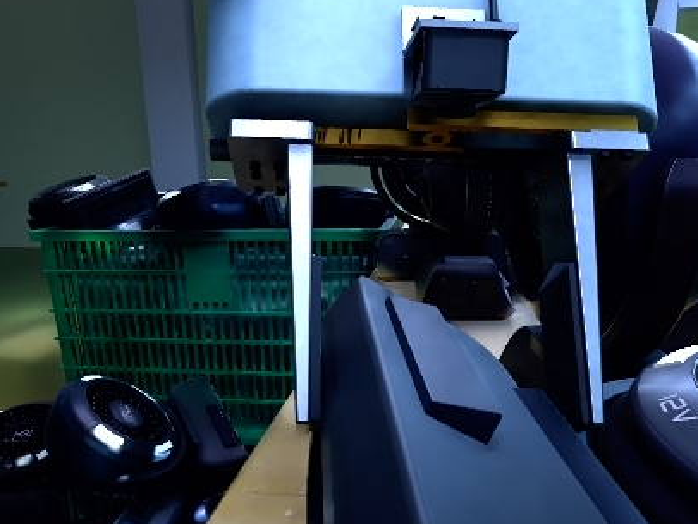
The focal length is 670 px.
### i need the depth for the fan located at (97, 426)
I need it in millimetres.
867

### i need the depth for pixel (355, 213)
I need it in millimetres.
1282

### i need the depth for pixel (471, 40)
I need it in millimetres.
190

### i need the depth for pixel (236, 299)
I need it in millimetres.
1294

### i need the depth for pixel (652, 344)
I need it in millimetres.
350

